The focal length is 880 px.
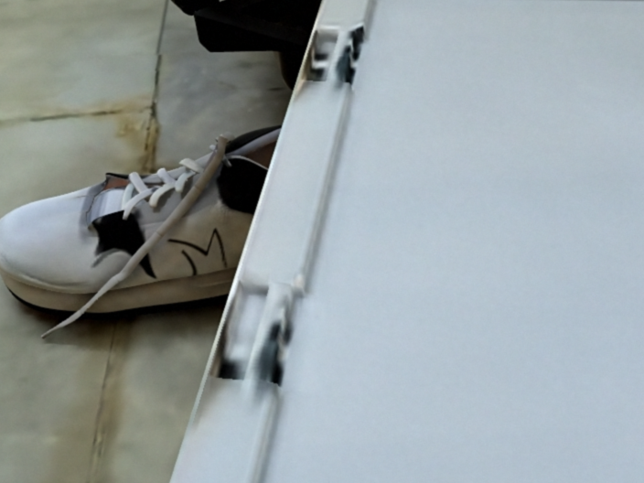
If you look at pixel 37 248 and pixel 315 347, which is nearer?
pixel 315 347

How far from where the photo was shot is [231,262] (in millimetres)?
609

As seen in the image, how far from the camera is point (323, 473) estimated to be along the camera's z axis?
0.573 feet

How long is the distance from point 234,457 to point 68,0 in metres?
0.863

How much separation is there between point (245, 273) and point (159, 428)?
1.267ft

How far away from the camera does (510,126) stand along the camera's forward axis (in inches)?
9.60

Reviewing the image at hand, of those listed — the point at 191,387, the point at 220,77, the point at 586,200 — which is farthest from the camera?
the point at 220,77

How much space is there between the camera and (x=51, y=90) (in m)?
0.832

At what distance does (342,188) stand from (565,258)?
6.0 cm

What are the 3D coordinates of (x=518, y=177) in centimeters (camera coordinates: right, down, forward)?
(5.1, -1.7, 22.9)

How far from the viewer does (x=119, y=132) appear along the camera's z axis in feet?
2.559

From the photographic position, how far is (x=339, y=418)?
18.3 centimetres

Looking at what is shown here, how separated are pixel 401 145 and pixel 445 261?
0.045 metres

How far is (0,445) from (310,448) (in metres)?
0.449

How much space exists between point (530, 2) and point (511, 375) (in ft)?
0.494

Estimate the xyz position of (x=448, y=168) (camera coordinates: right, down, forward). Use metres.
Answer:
(0.034, -0.019, 0.234)

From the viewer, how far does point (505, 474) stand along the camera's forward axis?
6.74 inches

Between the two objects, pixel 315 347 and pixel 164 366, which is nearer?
pixel 315 347

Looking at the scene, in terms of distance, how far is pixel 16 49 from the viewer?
88.4 centimetres

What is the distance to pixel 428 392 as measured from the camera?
0.185 meters

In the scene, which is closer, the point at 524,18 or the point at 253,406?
the point at 253,406

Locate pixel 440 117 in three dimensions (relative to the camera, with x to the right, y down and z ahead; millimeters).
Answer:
(34, -35, 249)

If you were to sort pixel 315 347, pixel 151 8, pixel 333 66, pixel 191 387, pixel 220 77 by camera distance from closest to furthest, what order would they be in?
1. pixel 315 347
2. pixel 333 66
3. pixel 191 387
4. pixel 220 77
5. pixel 151 8
